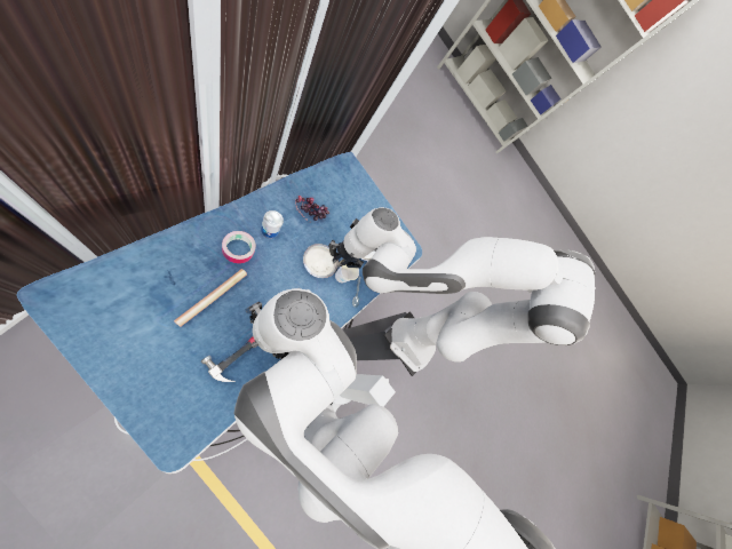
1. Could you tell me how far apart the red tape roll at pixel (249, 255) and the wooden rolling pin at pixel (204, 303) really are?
I'd say 20.1 cm.
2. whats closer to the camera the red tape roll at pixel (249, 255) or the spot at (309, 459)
The spot at (309, 459), it seems.
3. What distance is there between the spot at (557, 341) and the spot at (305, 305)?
It's about 49.6 cm.
